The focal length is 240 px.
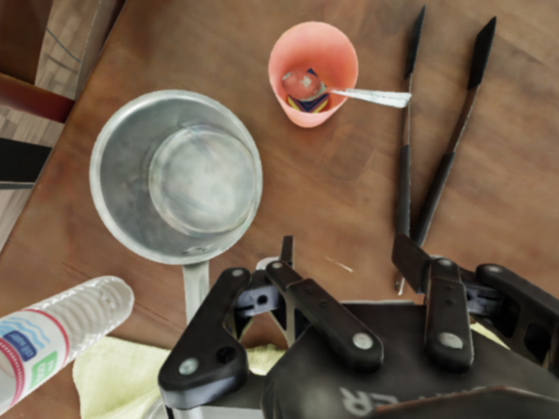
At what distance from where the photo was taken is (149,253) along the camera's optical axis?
231 millimetres

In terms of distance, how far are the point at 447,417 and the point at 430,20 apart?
1.246 ft

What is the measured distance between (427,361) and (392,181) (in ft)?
0.837

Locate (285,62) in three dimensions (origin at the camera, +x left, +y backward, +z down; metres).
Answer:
(-0.007, -0.237, -0.143)

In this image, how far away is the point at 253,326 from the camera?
316mm

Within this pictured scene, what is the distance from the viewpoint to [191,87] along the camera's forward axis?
30.0 centimetres

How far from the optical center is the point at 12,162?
48.5 cm

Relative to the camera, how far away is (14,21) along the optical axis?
0.879 feet

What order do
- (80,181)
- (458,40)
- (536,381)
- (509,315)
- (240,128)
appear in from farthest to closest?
(80,181), (458,40), (240,128), (509,315), (536,381)

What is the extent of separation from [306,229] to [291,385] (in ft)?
0.787

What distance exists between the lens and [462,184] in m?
0.285

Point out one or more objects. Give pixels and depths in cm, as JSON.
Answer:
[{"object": "utensil", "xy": [300, 91], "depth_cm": 24.4}, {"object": "grey saucepan", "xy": [169, 148], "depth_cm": 29.9}]

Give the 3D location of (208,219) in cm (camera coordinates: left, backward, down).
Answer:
(8.4, -30.2, 1.2)

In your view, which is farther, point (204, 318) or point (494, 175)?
point (494, 175)

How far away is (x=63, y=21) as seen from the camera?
107.6 centimetres

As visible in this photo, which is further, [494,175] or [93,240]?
[93,240]

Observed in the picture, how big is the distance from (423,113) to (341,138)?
0.332ft

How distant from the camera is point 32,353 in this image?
0.198m
